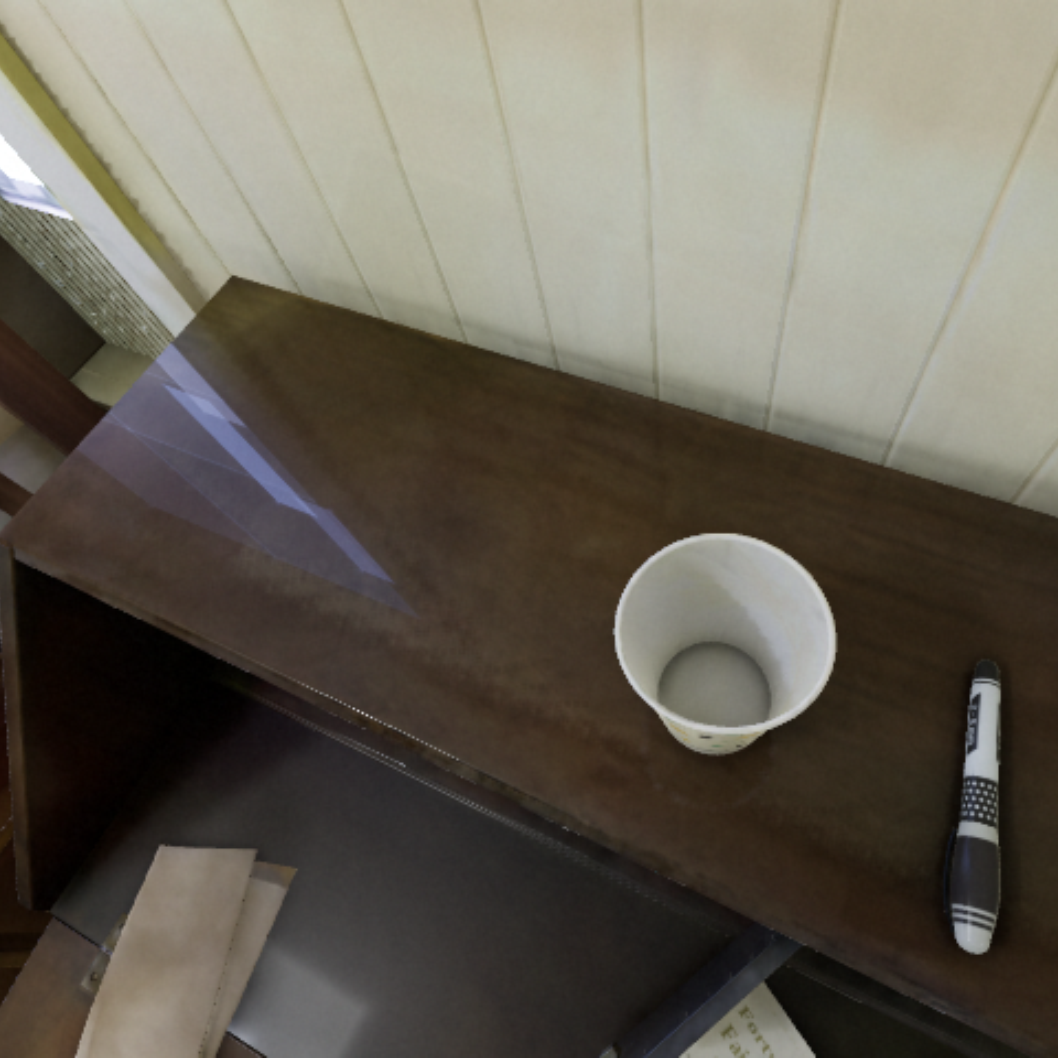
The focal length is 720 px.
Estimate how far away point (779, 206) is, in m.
0.361
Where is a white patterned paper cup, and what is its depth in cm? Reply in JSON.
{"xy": [728, 638], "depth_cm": 39.5}
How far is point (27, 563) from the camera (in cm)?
48.8
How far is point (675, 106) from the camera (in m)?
0.340
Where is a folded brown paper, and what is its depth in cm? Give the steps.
Location: (184, 1008)
Endpoints: (121, 933), (245, 987)
Size in pixels = √((245 − 121)² + (987 − 933)²) = 135 px
Physical size ≈ 11.4 cm
Depth = focal length × physical size ÷ size in pixels = 720 × 11.4 ÷ 135 = 60.8 cm
